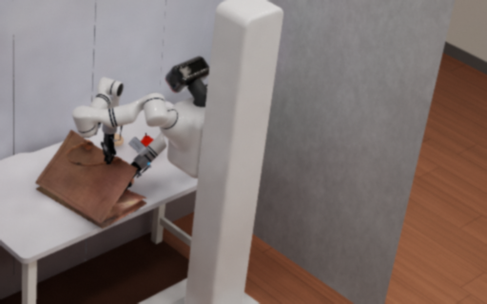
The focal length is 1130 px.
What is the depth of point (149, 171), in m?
4.684
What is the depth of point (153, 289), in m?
5.193
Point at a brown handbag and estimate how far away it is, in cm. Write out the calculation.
Pixel: (95, 195)
Edge pixels: (52, 158), (137, 209)
Span in pixels = √((137 - 52)² + (209 - 158)²) = 99 px
True span ≈ 39.7 cm
Distance from the camera = focal length × true span / span in pixels = 1130 × 39.7 / 99 = 453.1 cm
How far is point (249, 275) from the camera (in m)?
5.361
